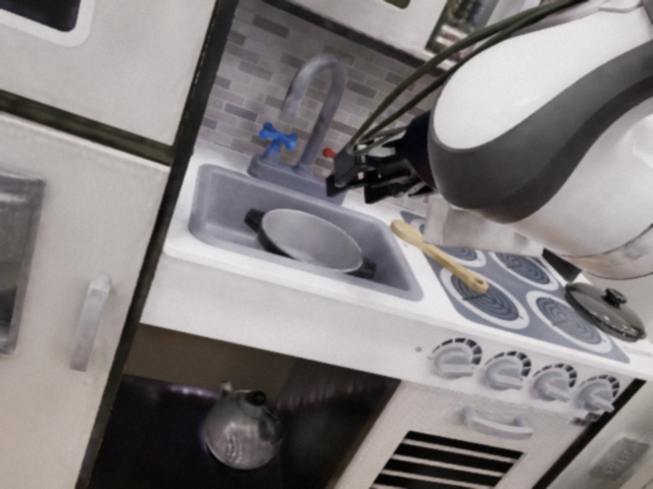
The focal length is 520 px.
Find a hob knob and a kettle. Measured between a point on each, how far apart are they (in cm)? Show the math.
Hob knob: pixel (501, 370), depth ≈ 59.2 cm
Kettle: pixel (249, 406), depth ≈ 78.9 cm
Difference across the image ≈ 33.0 cm
Depth difference = 78.9 - 59.2 = 19.7 cm
Distance = sqrt(difference across the image^2 + depth difference^2) = sqrt(33.0^2 + 19.7^2) = 38.4 cm
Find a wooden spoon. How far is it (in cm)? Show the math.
Pixel: (471, 281)
Edge pixels: (391, 222), (486, 289)
Size in the image = sqrt((486 - 391)^2 + (289 - 222)^2) = 116 px
Actual size ≈ 14.6 cm
Depth = focal length * actual size / size in the image = 520 * 14.6 / 116 = 65.4 cm
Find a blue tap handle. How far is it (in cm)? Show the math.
Pixel: (268, 130)
Edge pixels: (260, 130), (295, 145)
Size in the image = sqrt((295 - 260)^2 + (145 - 130)^2) = 38 px
Actual size ≈ 4.5 cm
Depth = focal length * actual size / size in the image = 520 * 4.5 / 38 = 61.6 cm
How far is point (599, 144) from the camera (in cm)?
23.3
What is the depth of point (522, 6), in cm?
51.3
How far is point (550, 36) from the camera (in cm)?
24.2
